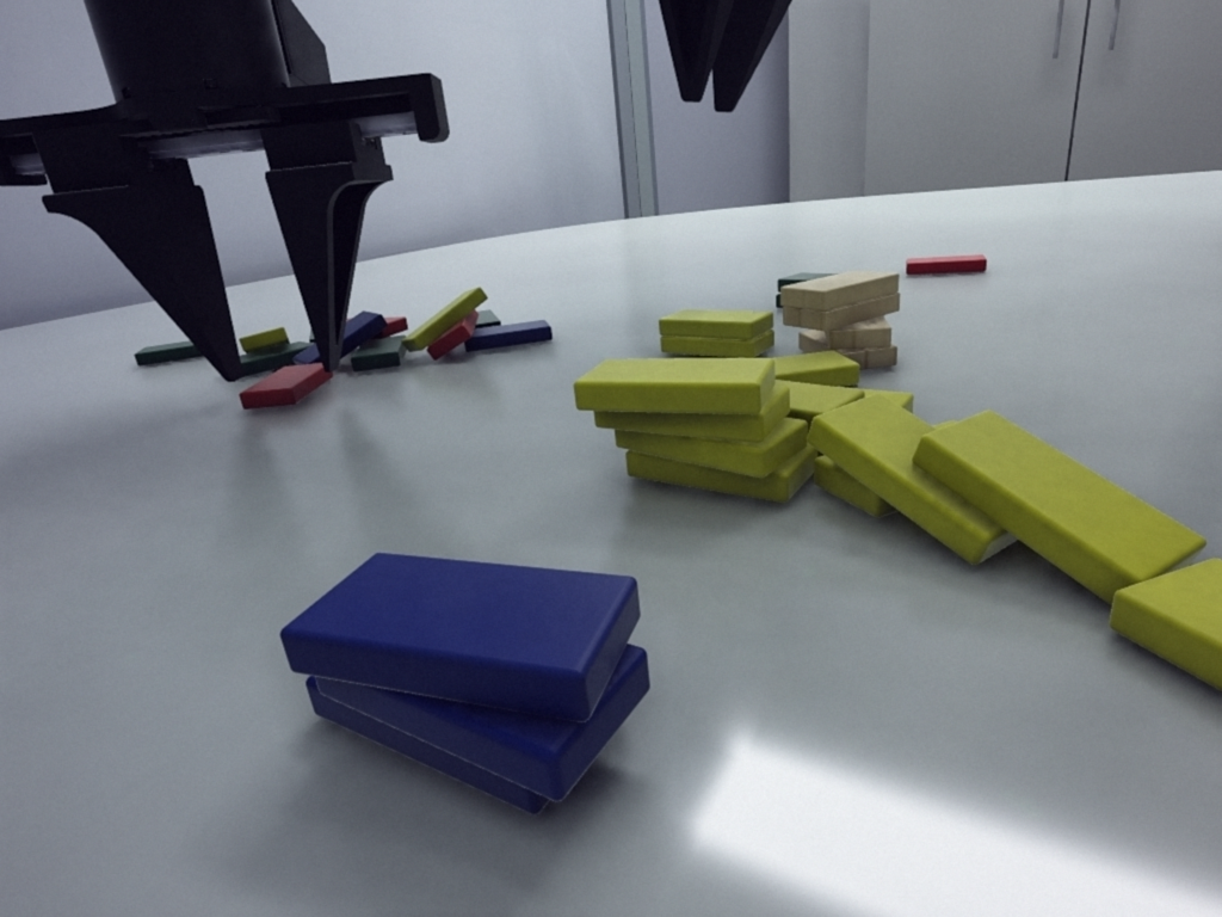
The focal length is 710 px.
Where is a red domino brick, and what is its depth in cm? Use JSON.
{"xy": [276, 386], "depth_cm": 28.0}
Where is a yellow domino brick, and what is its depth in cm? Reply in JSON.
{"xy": [843, 435], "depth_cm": 14.4}
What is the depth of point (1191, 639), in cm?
9.5
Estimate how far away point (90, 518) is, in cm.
19.1
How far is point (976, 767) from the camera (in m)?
0.087
